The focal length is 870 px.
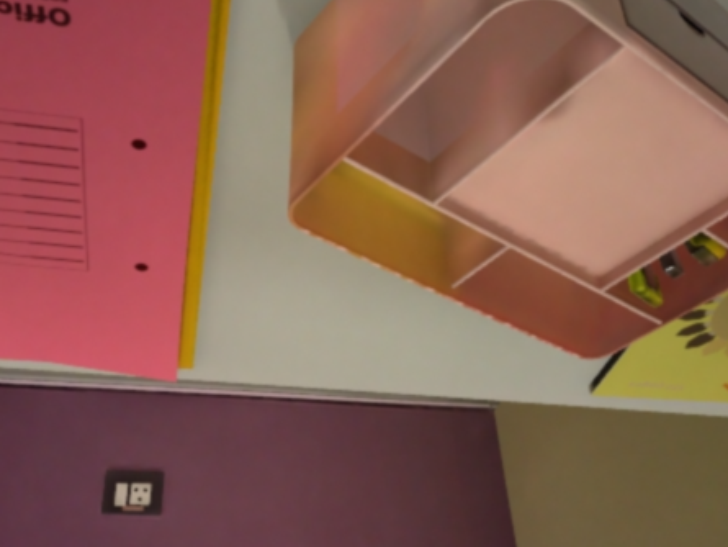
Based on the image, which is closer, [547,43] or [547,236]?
[547,43]

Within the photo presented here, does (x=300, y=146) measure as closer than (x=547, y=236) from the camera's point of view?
Yes

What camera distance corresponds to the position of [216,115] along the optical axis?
1.360 feet

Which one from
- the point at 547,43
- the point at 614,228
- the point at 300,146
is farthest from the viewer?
the point at 614,228

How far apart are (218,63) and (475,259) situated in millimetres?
144

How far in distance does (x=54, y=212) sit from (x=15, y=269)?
0.060 meters

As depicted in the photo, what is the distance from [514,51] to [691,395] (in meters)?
0.422

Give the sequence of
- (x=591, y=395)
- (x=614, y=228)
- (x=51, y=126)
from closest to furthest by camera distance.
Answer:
1. (x=614, y=228)
2. (x=51, y=126)
3. (x=591, y=395)

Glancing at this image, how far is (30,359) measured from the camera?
56.8cm

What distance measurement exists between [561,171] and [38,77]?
22.9 centimetres

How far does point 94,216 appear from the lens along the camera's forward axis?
0.458 m

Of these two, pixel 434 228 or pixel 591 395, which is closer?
pixel 434 228

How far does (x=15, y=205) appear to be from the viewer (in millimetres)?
447

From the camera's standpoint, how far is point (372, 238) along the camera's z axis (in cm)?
37.2

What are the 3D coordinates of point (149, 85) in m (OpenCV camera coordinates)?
(-0.096, -0.084, 0.389)

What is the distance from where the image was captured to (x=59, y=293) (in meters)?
0.512

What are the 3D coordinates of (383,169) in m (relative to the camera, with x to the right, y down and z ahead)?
(0.007, -0.039, 0.330)

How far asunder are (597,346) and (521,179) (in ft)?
0.445

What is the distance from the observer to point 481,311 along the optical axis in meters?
0.400

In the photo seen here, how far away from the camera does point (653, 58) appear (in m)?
0.292

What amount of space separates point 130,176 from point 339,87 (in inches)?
5.81

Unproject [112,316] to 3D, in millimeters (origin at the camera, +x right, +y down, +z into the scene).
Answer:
(-155, 27, 534)

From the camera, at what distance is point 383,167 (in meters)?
0.330
